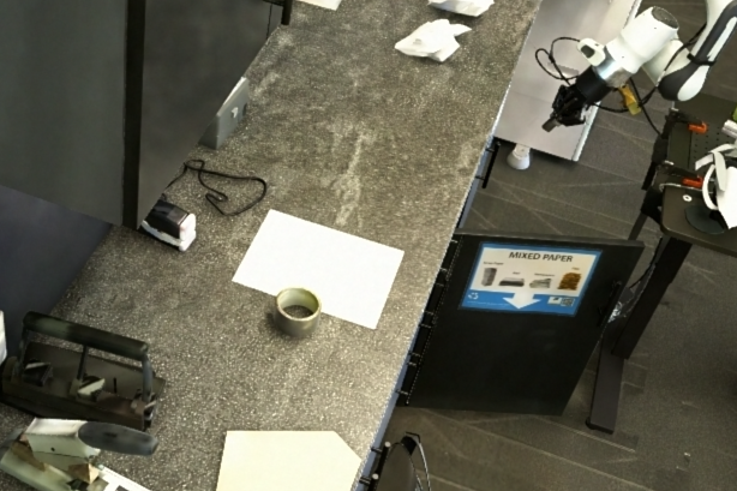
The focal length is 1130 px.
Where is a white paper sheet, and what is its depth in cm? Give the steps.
Position in the image: (354, 297)
Edges: (252, 244), (388, 290)
Span in the image = √((388 − 252)² + (290 − 244)²) = 144 px
Physical span ≈ 28.1 cm
Distance = focal length × physical span / span in the image = 1130 × 28.1 / 144 = 220.5 cm
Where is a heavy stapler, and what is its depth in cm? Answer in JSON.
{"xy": [63, 456], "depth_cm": 173.1}
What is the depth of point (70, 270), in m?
2.081
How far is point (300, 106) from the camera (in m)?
2.559
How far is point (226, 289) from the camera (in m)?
2.136
